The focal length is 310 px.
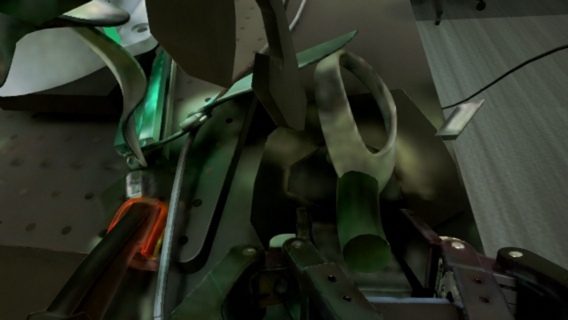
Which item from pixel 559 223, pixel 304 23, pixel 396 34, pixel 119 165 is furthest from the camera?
pixel 559 223

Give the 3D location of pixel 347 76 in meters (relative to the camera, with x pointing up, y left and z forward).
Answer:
(0.078, -0.059, 0.286)

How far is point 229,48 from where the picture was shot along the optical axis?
11.6 cm

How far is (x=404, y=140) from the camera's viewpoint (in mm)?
220

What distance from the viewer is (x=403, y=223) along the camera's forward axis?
15.4 centimetres

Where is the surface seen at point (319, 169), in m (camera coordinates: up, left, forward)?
(-0.007, -0.025, 0.216)

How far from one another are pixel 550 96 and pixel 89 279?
1.925 metres

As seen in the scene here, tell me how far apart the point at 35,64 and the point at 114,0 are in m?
0.077

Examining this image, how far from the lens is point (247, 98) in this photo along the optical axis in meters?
0.257

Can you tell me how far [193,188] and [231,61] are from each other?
106 millimetres

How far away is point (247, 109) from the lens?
0.247 m

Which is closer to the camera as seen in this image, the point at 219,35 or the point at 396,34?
the point at 219,35

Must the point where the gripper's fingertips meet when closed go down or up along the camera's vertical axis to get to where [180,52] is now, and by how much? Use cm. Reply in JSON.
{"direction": "up", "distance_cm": 6.9}

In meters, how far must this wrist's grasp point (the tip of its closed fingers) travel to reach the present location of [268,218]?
0.050

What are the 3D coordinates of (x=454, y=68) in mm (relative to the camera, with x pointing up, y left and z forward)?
(495, -930, 1669)

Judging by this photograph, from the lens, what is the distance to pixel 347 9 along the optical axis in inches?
14.83

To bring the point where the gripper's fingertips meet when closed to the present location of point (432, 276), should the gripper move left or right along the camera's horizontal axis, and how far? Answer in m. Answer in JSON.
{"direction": "right", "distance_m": 0.027}

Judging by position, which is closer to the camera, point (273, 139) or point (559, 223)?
point (273, 139)

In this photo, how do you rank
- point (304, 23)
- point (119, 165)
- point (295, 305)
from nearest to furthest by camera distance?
1. point (295, 305)
2. point (119, 165)
3. point (304, 23)

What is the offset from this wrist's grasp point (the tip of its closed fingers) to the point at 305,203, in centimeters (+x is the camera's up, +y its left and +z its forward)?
(0.8, 2.3, 2.4)

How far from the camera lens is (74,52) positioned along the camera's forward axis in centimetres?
22.3

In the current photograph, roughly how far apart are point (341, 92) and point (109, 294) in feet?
0.546

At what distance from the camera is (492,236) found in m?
1.037

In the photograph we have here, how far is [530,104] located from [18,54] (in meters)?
1.821

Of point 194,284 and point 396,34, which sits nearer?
point 194,284

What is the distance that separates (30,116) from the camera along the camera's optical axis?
0.269 meters

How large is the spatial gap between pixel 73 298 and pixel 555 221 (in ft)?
4.532
